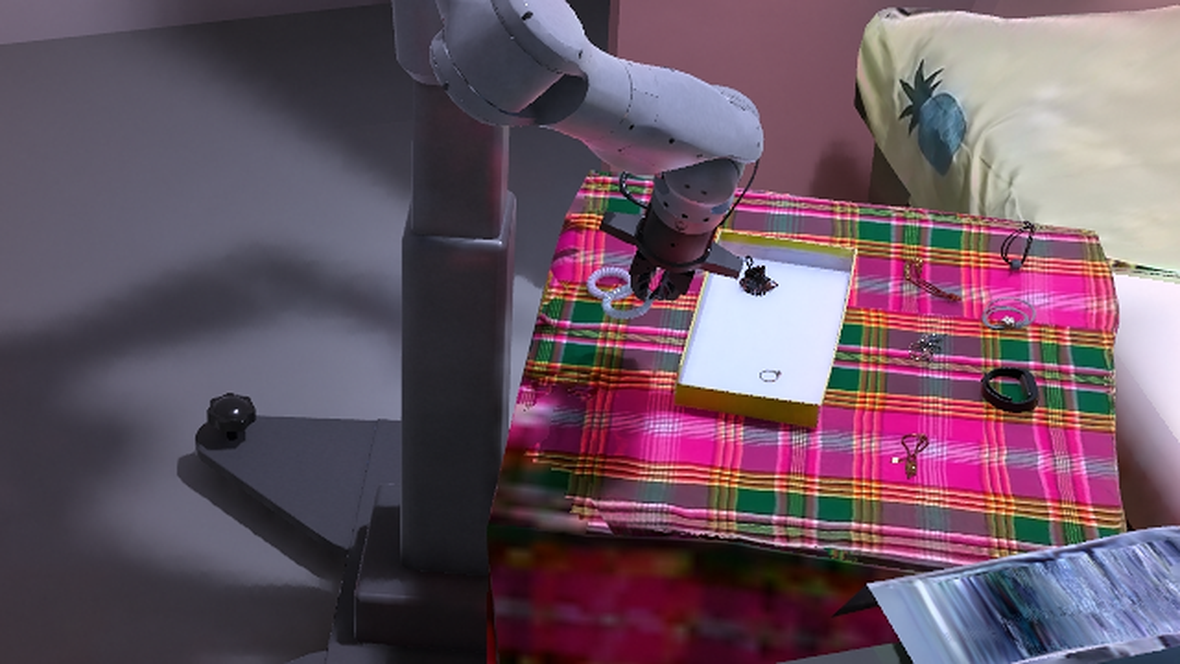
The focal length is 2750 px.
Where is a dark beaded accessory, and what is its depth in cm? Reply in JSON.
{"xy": [758, 277], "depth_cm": 301.2}
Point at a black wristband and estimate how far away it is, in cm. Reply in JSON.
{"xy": [1029, 397], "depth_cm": 287.6}
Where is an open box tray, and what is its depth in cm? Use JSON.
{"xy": [786, 332], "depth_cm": 296.6}
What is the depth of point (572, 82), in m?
2.438
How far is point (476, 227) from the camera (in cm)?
305.2
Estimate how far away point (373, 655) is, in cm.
334.3
